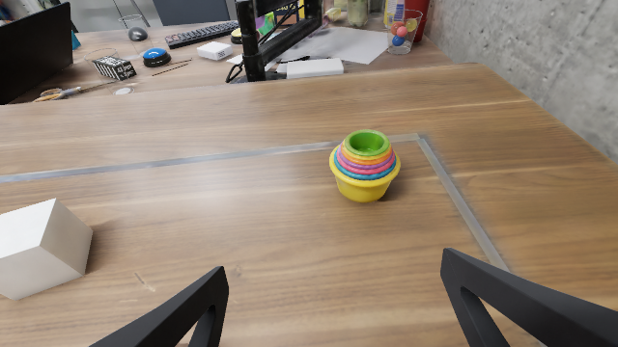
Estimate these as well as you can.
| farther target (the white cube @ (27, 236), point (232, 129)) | point (232, 129) |
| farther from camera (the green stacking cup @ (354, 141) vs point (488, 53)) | point (488, 53) |
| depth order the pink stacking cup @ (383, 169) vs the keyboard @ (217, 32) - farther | the keyboard |
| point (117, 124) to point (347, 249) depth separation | 9 in |
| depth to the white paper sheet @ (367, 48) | 33 in |
